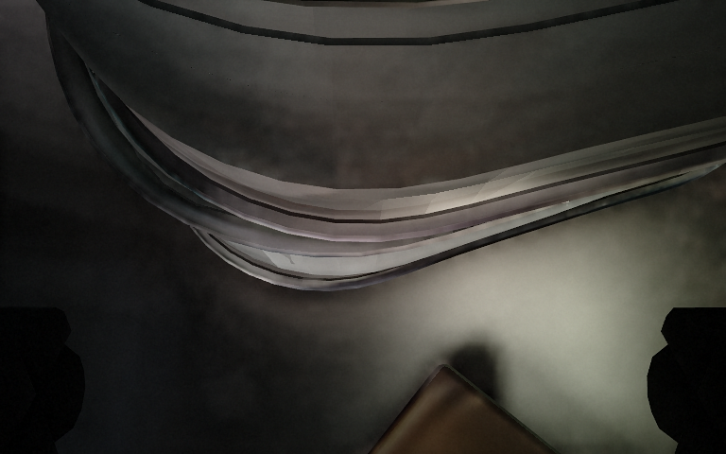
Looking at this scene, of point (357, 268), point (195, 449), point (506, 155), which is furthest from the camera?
point (195, 449)

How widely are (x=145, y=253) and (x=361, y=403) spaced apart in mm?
65

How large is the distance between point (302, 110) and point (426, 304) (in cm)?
11.0

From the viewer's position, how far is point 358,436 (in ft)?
0.496

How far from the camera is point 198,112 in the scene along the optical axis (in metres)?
0.061

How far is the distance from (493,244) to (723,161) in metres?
0.069

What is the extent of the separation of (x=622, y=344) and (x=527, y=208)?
0.261 ft

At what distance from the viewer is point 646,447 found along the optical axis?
15.1cm

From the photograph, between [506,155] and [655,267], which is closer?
[506,155]

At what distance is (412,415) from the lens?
14.4cm

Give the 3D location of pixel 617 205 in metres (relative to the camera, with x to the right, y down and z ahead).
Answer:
(0.064, -0.005, 0.163)

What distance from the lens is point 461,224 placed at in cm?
9.3

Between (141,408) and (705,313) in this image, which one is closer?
(705,313)

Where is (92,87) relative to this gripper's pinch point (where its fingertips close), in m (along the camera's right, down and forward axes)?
(-0.043, -0.037, 0.015)

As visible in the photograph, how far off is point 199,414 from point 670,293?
118 mm

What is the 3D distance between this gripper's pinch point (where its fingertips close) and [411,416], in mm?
65

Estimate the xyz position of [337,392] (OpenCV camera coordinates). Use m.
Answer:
(-0.006, 0.039, 0.153)

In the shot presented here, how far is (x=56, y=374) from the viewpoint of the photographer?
0.082 metres

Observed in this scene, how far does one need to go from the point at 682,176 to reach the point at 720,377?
102 mm

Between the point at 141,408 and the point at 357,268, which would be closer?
the point at 357,268

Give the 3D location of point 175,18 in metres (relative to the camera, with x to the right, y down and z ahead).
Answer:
(-0.013, -0.015, 0.046)

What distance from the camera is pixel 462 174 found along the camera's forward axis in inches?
2.79

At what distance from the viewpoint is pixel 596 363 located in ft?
0.508

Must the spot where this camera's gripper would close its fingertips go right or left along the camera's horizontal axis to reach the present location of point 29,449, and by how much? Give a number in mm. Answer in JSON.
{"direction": "left", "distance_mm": 38}

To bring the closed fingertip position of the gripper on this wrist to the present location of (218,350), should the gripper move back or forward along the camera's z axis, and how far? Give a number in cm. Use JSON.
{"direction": "forward", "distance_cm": 6.9}

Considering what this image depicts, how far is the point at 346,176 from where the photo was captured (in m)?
0.068

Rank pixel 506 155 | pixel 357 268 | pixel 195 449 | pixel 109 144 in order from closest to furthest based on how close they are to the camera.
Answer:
pixel 506 155 < pixel 109 144 < pixel 357 268 < pixel 195 449
